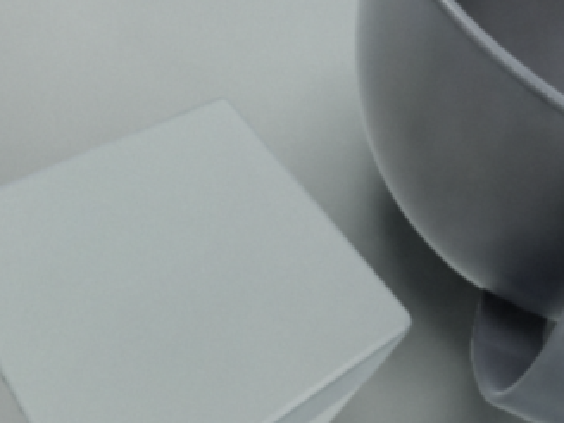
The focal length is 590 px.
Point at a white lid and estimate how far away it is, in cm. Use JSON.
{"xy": [206, 354], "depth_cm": 8.8}
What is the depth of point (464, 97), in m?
0.14
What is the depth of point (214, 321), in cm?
9.1
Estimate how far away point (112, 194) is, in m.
0.10
